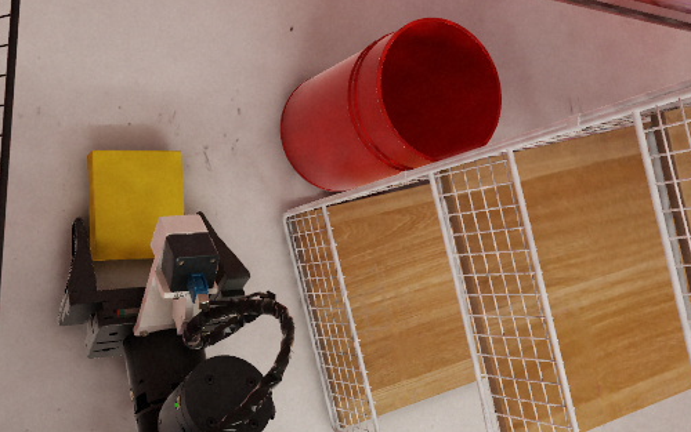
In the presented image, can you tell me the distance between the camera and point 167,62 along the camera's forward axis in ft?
2.358

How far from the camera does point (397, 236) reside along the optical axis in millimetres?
787

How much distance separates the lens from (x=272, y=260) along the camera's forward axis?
2.443 ft

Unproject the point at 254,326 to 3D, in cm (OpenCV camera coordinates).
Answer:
(-7.6, 9.3, 73.2)

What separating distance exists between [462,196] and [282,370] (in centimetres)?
15.4

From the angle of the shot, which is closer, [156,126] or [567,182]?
[567,182]

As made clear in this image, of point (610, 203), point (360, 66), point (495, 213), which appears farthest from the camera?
point (360, 66)

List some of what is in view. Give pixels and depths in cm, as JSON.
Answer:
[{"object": "white wire shelf", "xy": [565, 278], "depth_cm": 57.1}]

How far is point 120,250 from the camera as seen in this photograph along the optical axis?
0.661 meters

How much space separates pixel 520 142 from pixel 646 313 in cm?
20.3

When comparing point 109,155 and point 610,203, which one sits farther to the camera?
point 109,155

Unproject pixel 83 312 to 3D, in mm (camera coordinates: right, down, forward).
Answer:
(-183, 68, 608)

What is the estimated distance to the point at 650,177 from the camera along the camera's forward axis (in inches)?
15.56

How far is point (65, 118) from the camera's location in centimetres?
67.7

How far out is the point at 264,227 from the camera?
2.441 feet

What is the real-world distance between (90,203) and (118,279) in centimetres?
6.3

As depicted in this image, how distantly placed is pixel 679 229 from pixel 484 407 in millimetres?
196

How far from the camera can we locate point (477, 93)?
2.213 feet
